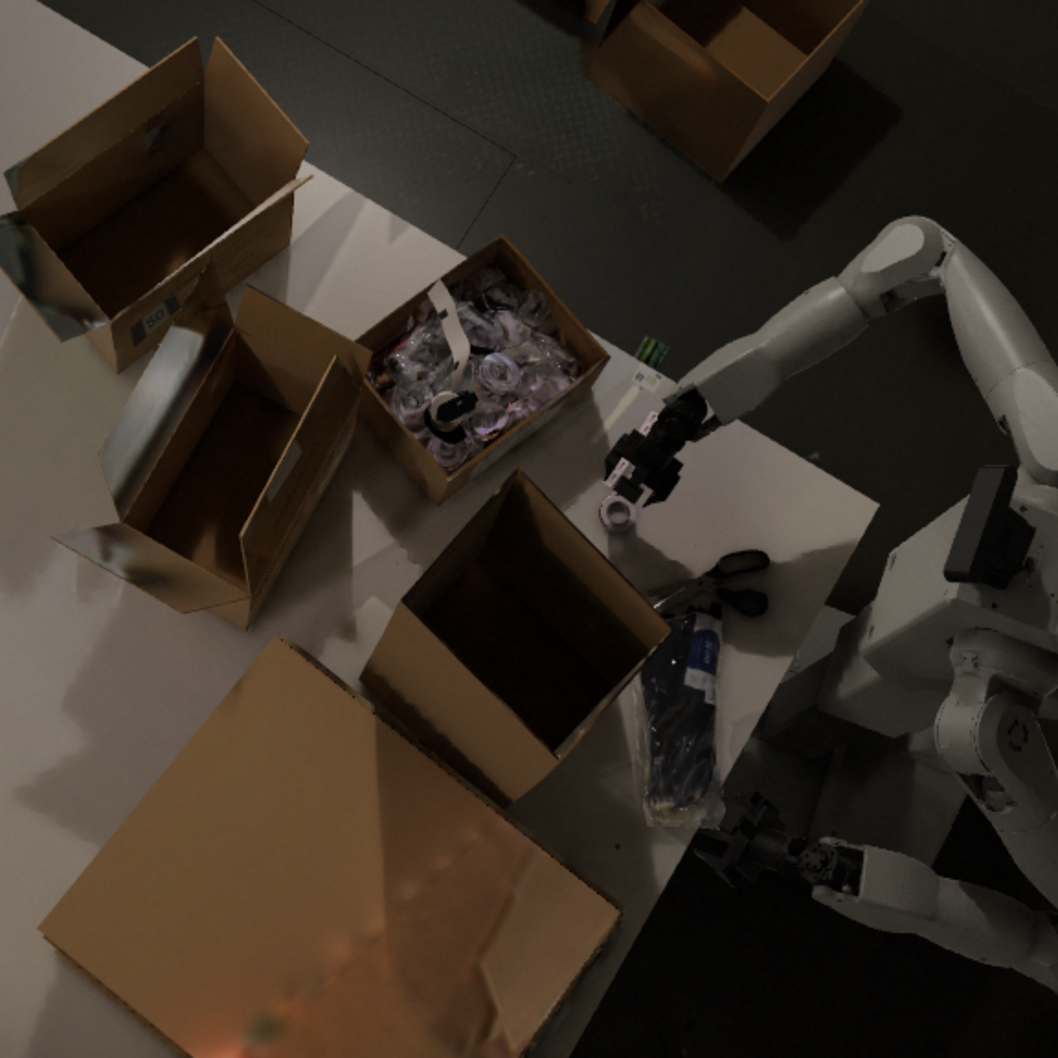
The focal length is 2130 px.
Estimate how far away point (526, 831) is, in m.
3.368
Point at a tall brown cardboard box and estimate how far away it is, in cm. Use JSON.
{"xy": [487, 645], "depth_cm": 359.4}
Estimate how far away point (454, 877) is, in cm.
332.6
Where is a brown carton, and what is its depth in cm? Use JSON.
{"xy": [221, 507], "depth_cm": 361.6}
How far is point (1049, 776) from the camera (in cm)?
301.2
